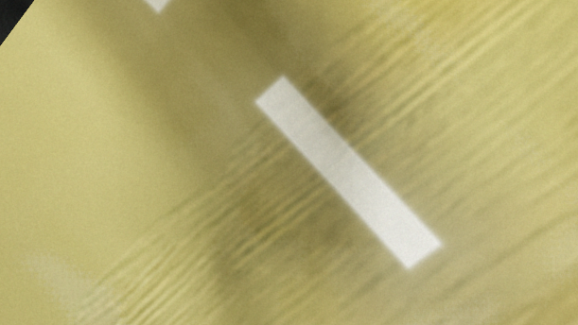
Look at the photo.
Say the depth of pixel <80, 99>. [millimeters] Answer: 201 mm
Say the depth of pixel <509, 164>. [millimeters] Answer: 190 mm
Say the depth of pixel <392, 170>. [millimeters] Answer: 193 mm
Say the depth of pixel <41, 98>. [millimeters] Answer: 202 mm
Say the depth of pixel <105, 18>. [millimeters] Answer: 195 mm
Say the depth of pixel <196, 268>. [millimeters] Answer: 206 mm
